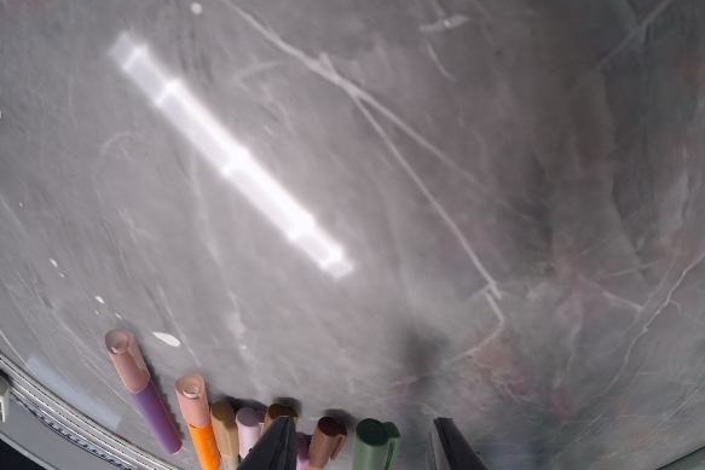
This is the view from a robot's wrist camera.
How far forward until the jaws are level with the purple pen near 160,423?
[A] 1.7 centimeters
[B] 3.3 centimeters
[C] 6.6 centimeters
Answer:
C
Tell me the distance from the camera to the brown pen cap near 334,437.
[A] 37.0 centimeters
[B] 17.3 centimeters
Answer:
B
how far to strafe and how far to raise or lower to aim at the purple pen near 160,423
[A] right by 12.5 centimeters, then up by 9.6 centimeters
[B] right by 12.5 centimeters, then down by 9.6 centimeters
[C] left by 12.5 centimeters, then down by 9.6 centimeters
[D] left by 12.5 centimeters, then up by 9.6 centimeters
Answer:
C
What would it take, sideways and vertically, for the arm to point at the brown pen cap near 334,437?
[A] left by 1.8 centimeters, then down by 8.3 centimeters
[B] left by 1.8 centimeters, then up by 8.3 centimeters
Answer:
A
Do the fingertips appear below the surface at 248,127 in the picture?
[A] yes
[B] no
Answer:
A
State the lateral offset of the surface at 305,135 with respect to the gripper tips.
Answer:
left by 1.3 centimeters
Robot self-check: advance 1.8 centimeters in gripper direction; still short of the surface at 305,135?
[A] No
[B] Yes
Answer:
B
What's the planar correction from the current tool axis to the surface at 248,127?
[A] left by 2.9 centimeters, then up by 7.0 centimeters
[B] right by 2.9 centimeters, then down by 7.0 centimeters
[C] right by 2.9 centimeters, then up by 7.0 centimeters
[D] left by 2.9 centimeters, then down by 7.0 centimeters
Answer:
A
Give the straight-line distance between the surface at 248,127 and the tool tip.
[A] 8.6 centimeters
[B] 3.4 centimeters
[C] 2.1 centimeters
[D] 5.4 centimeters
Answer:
A
